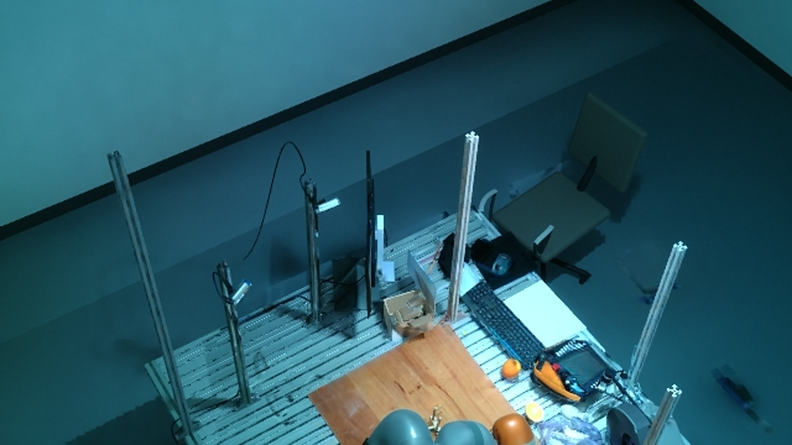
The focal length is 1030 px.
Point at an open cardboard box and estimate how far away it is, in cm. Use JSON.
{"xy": [399, 315], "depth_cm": 381.5}
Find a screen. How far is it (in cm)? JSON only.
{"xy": [358, 298], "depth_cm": 398.7}
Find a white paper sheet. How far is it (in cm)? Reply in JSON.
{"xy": [537, 309], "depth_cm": 398.6}
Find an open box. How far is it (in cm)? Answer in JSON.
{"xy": [394, 304], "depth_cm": 391.4}
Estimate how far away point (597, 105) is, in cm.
454.6
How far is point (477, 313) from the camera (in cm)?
393.8
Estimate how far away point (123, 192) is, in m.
2.620
